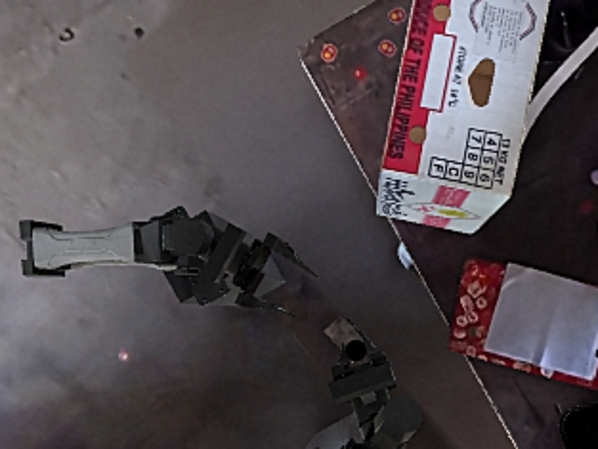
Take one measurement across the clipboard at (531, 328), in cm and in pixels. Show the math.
Actual span ≈ 21.4 cm
Edge pixels: (521, 368), (546, 273)
Span in the image = √((546 − 521)² + (368 − 273)²) = 98 px
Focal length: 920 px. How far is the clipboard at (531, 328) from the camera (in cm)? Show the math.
Depth = focal length × actual span ÷ span in the image = 920 × 21.4 ÷ 98 = 200.9 cm
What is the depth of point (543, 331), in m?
2.007
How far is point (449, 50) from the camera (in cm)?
147.9
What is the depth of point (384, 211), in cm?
189.2
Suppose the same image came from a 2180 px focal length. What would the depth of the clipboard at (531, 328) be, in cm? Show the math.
Depth = focal length × actual span ÷ span in the image = 2180 × 21.4 ÷ 98 = 476.0 cm
